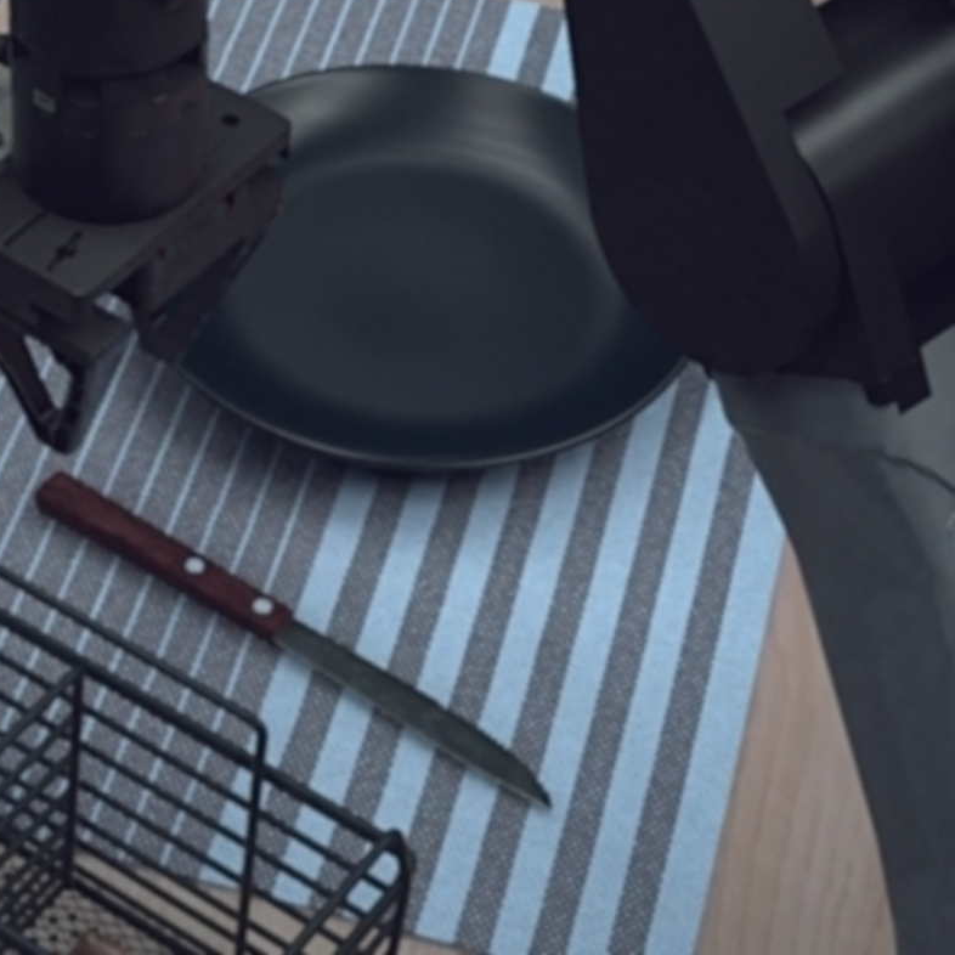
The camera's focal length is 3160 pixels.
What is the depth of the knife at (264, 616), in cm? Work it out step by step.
Physical size ≈ 19.4 cm
Edge pixels: (41, 484), (538, 778)
Apparent size = sqrt((538 - 41)^2 + (778 - 484)^2) = 577 px
Depth = focal length * physical size / apparent size = 3160 * 19.4 / 577 = 106.2 cm
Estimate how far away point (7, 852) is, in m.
0.866
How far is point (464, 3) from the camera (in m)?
1.269
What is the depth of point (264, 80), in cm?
122.7
